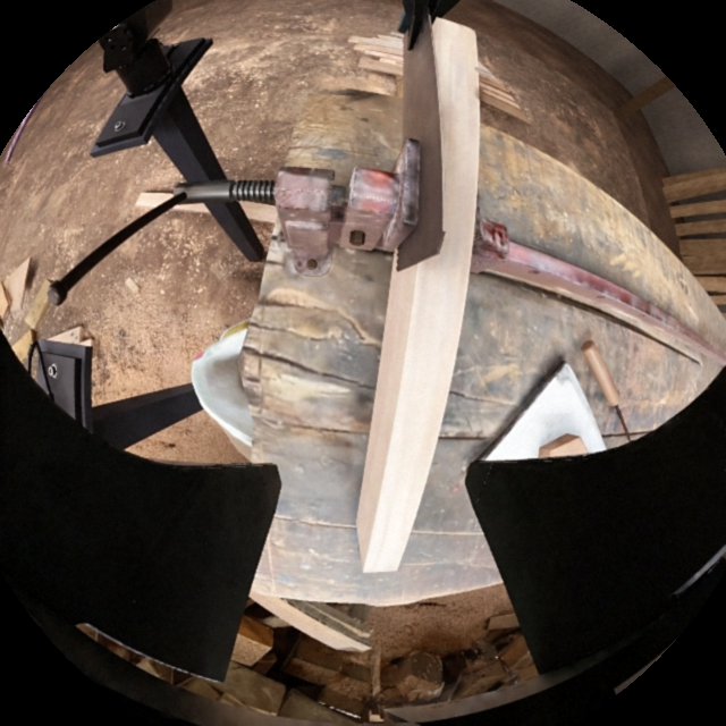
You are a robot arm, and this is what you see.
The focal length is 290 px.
> So how far is the wooden sawhorse at x=365, y=633 from the long light brown wooden plank at x=413, y=337?
Roughly 650 mm.
> Is the gap between the camera and the long light brown wooden plank at x=413, y=337 smaller than 200 mm? Reply YES or NO.
YES.
> Work out which of the wooden sawhorse at x=365, y=633 and point x=425, y=129 is closer to the camera.
Point x=425, y=129.
> Distance from point x=425, y=129 to point x=395, y=229?
Roughly 63 mm.
> From where this photo was taken, how far away is point x=458, y=52?
Roughly 97 mm.
